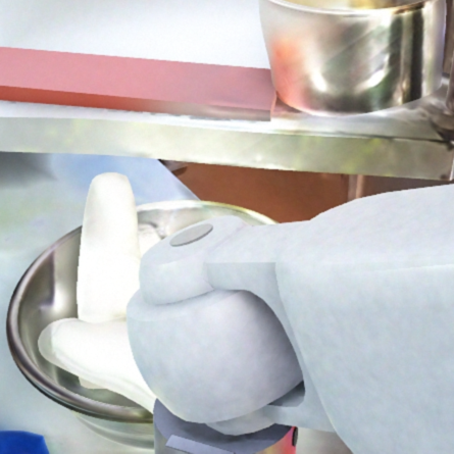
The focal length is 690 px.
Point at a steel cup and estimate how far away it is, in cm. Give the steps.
Pixel: (309, 14)
Edge pixels: (265, 42), (445, 22)
Apparent size = √((445 - 265)² + (42 - 22)²) = 181 px
Actual size ≈ 12.1 cm
Distance from the camera = focal length × actual size / apparent size = 690 × 12.1 / 181 = 46.1 cm
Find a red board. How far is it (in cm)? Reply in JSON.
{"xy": [204, 92], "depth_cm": 47.1}
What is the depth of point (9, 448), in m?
0.644
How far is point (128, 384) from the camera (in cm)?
57.3
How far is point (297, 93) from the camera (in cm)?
46.1
